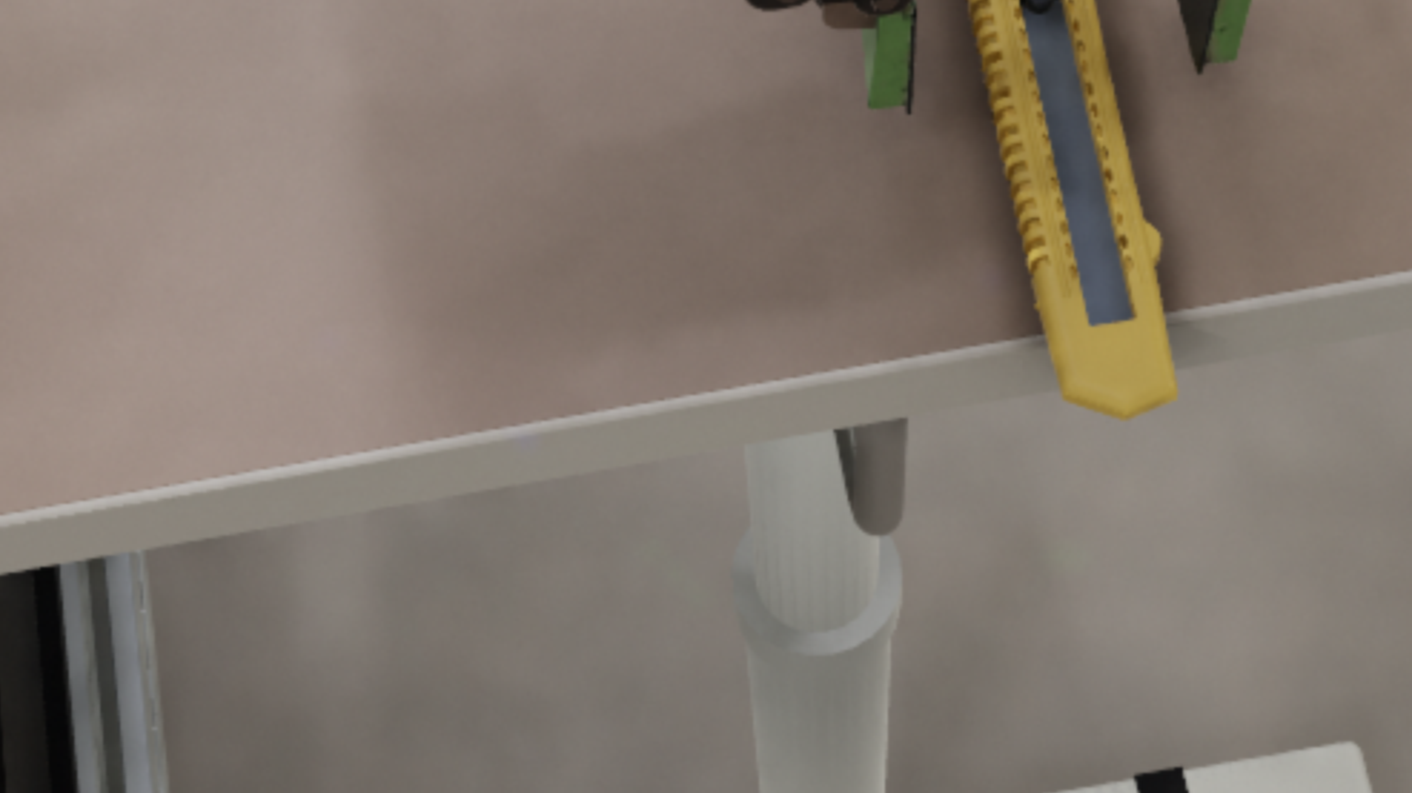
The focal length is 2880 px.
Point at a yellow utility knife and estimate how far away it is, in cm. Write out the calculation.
Pixel: (1075, 253)
Edge pixels: (1008, 186), (1128, 159)
Size in pixels = √((1128 - 1008)² + (186 - 159)²) = 123 px
Actual size ≈ 2.4 cm
Depth = focal length × actual size / size in pixels = 2880 × 2.4 / 123 = 56.2 cm
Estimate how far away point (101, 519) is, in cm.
57.5
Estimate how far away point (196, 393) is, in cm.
57.8
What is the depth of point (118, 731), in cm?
135.0
